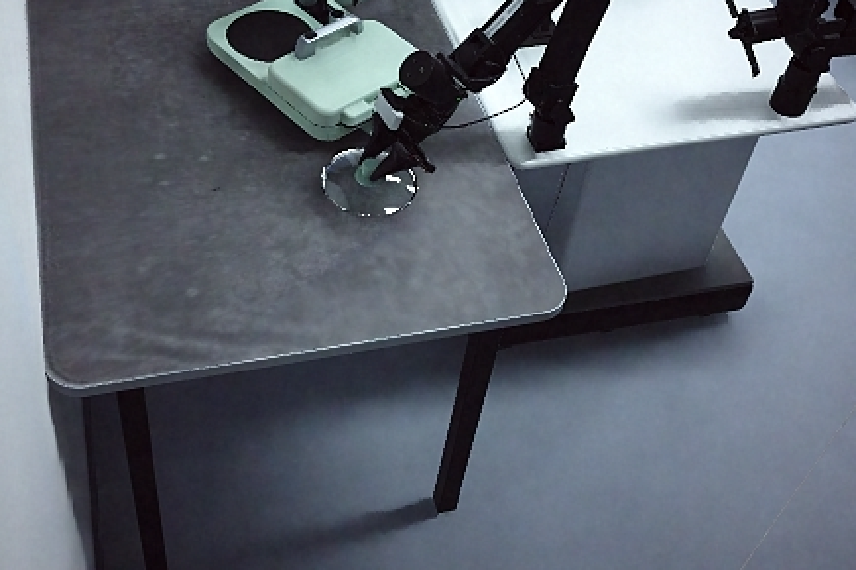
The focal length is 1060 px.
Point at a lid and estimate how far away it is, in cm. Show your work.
Position in the image: (384, 199)
Endpoints: (321, 182), (416, 182)
Apparent size = 416 - 321 = 95 px
Real size ≈ 15.6 cm
Depth = focal length * real size / apparent size = 1060 * 15.6 / 95 = 174.1 cm
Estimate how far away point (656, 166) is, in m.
2.201
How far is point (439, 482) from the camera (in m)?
2.128
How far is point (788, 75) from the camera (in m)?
1.950
